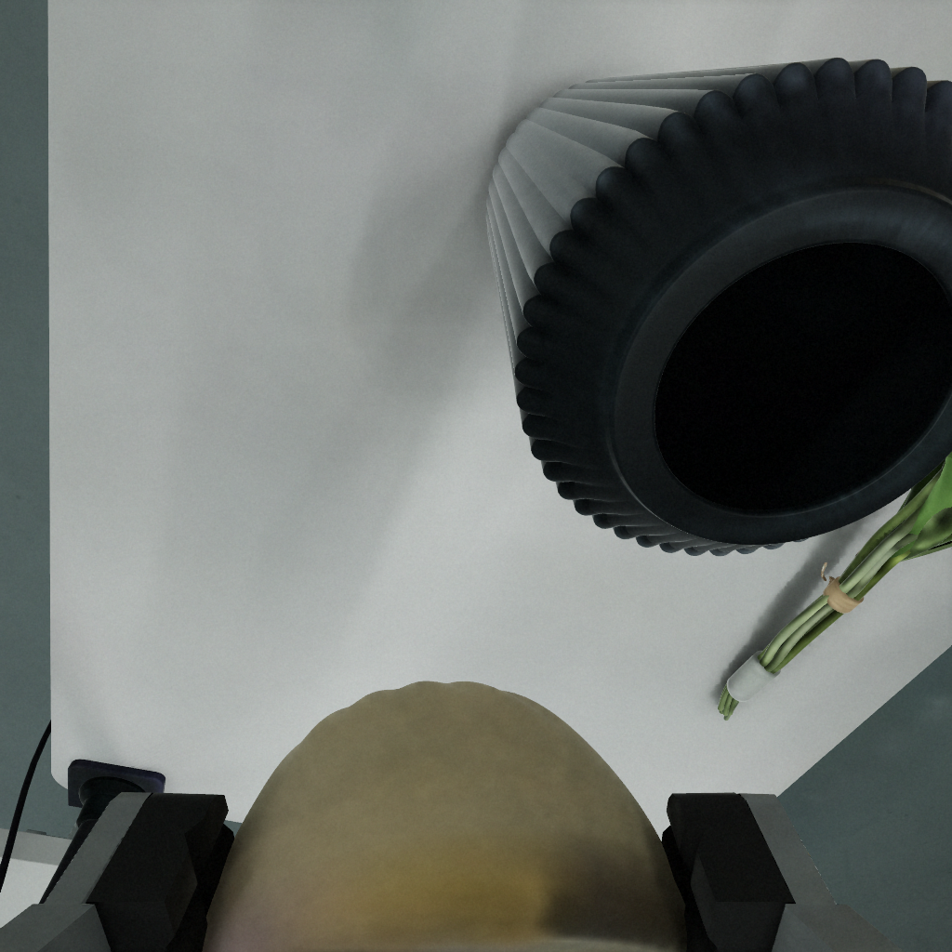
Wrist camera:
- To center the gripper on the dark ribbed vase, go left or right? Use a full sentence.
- The side of the gripper that the dark ribbed vase is on is the right.
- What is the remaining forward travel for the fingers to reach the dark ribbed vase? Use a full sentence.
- Looking down the gripper's axis, the fingertips are behind the dark ribbed vase by 31 mm.
